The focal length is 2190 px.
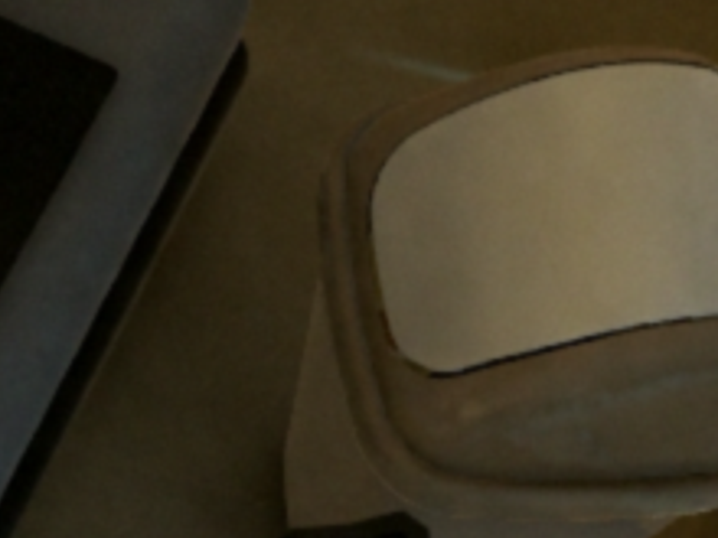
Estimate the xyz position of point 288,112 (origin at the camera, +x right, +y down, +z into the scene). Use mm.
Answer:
(-43, -96, 1350)

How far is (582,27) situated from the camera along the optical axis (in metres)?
1.45

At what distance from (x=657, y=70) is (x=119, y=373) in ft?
1.29

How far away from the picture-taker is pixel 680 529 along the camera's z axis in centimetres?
125.6

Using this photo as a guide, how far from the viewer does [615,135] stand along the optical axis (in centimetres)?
94.7

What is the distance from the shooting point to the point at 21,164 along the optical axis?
1.04 m

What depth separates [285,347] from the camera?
4.124 ft

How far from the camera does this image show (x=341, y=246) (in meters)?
0.99

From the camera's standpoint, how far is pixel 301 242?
1299mm

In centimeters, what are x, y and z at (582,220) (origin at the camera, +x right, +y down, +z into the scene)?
(9.5, -2.1, 92.9)

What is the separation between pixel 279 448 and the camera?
122.0cm

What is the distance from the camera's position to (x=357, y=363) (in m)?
0.96

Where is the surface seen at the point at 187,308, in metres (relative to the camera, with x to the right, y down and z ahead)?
(-0.098, 0.023, 1.255)
